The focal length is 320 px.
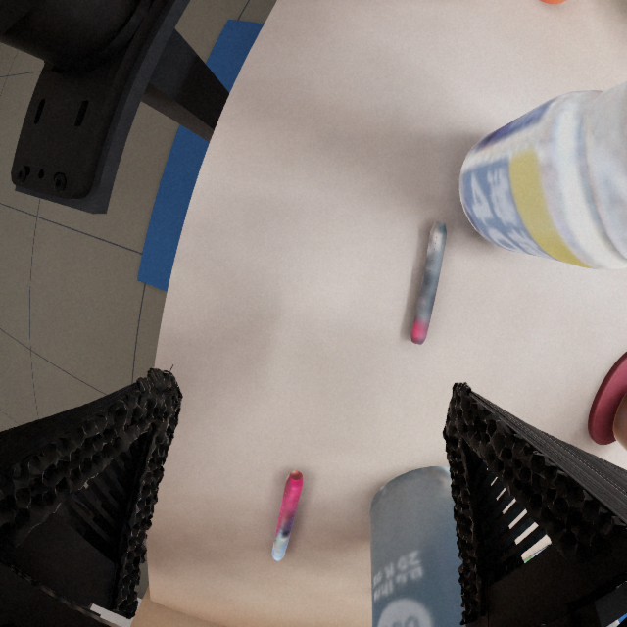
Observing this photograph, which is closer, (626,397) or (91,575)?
(91,575)

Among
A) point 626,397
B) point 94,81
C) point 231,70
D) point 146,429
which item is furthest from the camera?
point 231,70

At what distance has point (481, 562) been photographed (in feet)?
0.189

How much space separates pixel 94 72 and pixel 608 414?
40.0 centimetres

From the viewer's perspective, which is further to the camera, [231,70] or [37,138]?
[231,70]

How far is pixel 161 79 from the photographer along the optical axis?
15.2 centimetres

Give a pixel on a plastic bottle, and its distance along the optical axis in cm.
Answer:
[511, 204], 8.9 cm

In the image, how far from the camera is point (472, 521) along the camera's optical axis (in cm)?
6.6

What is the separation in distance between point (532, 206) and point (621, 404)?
0.690ft

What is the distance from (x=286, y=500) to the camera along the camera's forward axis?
0.591 ft

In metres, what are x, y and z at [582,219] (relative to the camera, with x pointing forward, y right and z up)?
(0.060, 0.071, 0.025)

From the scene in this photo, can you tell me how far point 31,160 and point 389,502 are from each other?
0.292m

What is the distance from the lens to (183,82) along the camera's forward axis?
0.177 meters

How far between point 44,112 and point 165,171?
825 millimetres

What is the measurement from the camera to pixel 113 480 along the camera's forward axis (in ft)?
0.208

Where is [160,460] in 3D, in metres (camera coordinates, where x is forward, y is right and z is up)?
(0.084, -0.048, -0.046)

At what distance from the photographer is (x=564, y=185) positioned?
0.061 metres

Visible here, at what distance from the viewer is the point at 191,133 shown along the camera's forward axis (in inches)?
30.70

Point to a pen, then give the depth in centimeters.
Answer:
(289,500), 17.9 centimeters
